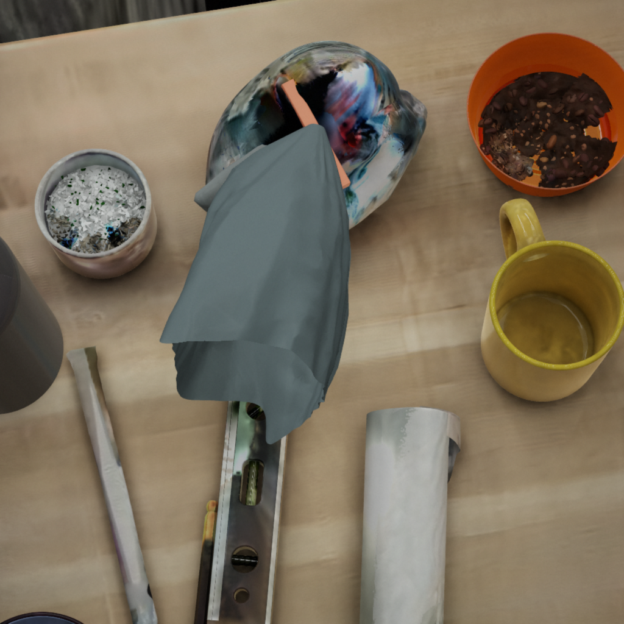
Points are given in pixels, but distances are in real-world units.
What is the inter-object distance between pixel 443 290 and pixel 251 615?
0.265 meters

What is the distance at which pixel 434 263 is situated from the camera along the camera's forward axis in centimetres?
111.7

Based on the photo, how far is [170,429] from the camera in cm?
108.6

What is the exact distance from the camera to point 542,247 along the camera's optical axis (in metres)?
1.014

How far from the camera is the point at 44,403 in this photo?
1.093m

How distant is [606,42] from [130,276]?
39.2 cm

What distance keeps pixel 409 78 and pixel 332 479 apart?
1.002ft

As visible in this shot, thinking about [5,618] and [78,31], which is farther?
[78,31]

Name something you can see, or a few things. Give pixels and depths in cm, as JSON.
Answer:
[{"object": "spirit level", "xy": [262, 527], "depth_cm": 105.0}, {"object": "long thin stick", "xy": [130, 557], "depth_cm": 104.9}, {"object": "white container", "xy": [83, 223], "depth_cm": 108.6}, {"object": "yellow mug", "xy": [543, 286], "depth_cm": 108.8}, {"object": "tied bag", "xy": [311, 100], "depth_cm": 102.7}, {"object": "white roll", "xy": [409, 548], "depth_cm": 100.5}]

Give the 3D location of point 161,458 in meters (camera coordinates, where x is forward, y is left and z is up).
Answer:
(1.081, 0.104, -0.101)

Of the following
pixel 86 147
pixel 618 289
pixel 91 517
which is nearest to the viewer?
pixel 618 289

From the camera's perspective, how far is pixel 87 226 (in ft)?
3.563

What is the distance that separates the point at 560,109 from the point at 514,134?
39 mm

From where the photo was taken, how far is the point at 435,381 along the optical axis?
109.2 cm

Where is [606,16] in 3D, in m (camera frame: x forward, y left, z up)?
(1.170, -0.220, 0.221)

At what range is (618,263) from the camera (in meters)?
1.115

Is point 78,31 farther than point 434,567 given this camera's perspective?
Yes

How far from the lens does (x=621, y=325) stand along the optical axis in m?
0.996
